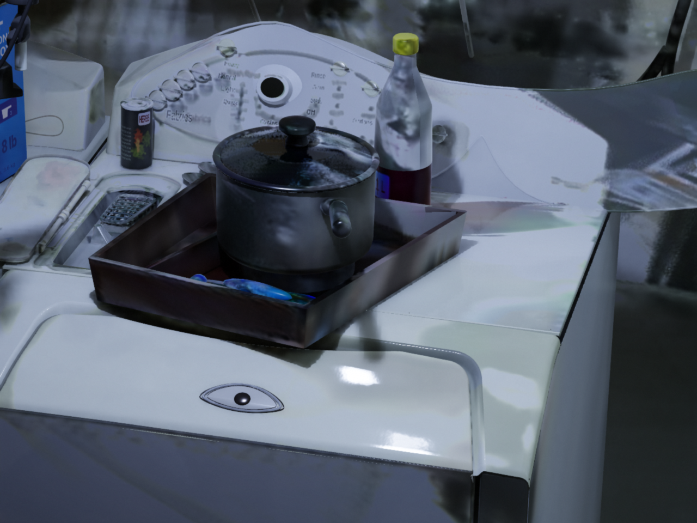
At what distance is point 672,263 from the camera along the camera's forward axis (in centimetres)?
399.9

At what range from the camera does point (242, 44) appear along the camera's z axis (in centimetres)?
356.1

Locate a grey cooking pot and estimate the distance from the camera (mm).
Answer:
(243, 233), 3143 mm

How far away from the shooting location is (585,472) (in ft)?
11.63

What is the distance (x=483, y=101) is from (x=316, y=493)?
0.67 metres

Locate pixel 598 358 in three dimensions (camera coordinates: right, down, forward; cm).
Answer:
(32.8, 12.7, 353.5)

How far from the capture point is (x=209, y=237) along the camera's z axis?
126.75 inches

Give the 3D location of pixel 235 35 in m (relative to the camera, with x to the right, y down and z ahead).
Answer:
(-0.150, -0.300, 3.564)

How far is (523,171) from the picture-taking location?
11.399 feet

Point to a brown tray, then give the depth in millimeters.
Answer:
(146, 282), 3125 millimeters

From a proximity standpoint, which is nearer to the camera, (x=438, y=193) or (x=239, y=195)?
(x=239, y=195)

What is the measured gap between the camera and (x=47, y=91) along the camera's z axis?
3.62 meters

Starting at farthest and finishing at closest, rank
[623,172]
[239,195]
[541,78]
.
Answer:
[541,78] → [623,172] → [239,195]

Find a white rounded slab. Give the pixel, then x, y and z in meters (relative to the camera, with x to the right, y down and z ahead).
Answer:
(41,205), at (-0.387, -0.070, 3.393)

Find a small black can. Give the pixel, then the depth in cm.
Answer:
(140, 157), 353.4 cm

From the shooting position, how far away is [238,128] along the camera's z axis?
3555 millimetres

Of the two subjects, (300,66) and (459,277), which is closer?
(459,277)

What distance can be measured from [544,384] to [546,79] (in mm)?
936

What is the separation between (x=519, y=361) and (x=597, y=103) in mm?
513

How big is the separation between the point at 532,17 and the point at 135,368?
3.356ft

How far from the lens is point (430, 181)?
3.37 m
